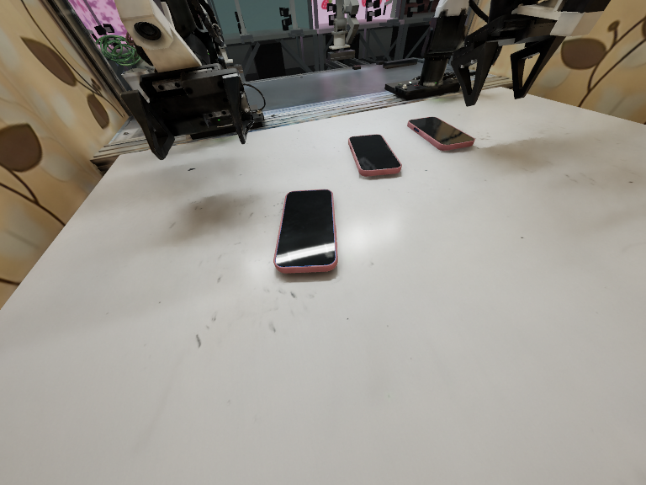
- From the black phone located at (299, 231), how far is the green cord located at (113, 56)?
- 103.4 centimeters
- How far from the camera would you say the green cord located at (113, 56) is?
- 70.5 centimeters
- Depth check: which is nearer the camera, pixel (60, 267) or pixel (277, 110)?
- pixel (60, 267)
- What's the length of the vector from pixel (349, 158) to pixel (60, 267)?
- 46.1 centimeters
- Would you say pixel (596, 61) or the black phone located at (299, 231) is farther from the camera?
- pixel (596, 61)
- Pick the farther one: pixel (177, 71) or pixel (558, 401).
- pixel (177, 71)
